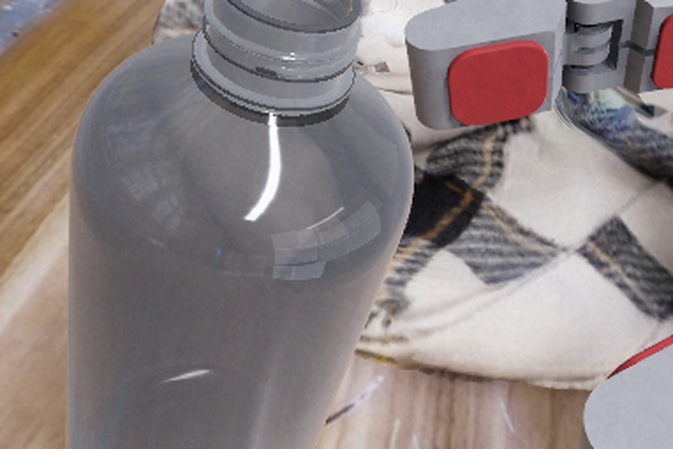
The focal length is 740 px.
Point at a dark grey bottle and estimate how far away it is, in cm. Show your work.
Location: (226, 252)
Edge pixels: (68, 210), (408, 215)
Apparent size = sqrt((408 - 68)**2 + (215 - 210)**2) = 340 px
Actual size ~ 6.1 cm
Depth = focal length * actual size / apparent size = 740 * 6.1 / 340 = 13.3 cm
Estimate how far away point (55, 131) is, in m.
0.311
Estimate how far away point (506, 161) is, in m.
0.345
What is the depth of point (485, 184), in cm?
33.5
